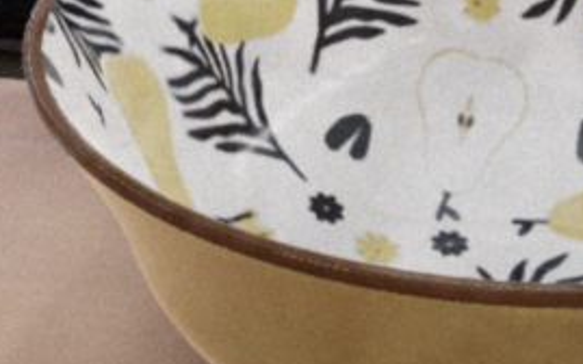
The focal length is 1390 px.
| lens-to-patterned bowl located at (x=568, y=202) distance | 21.1cm |
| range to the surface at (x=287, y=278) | 12.8cm |
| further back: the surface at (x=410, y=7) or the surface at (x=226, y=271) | the surface at (x=410, y=7) |
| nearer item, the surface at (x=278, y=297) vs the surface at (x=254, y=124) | the surface at (x=278, y=297) |
